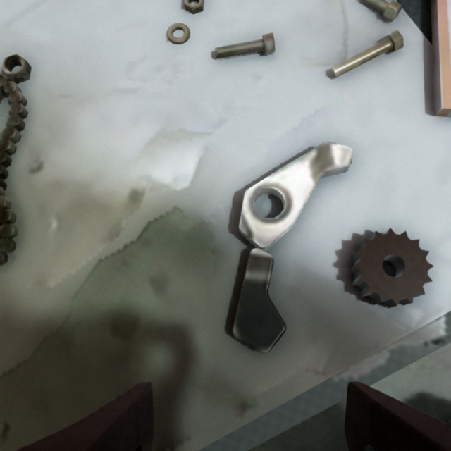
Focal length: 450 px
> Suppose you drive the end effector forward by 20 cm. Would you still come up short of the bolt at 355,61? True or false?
false
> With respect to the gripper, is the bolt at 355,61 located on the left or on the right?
right
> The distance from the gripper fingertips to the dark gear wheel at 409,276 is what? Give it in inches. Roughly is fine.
4 in
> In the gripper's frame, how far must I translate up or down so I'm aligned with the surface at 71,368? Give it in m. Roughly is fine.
0.04 m down
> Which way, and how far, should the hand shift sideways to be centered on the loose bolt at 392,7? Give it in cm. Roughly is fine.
8 cm to the right
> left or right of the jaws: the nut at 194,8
left
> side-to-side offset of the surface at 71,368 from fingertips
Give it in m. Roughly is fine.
0.07 m to the left
